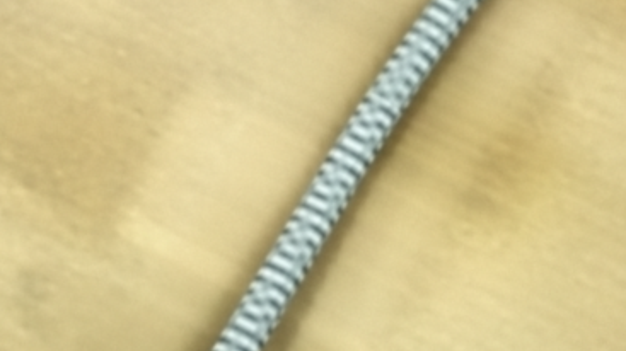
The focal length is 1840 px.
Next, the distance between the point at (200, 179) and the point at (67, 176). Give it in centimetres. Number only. 2.0
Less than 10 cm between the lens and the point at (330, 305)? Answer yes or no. no
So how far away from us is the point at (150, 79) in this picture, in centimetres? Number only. 27.7
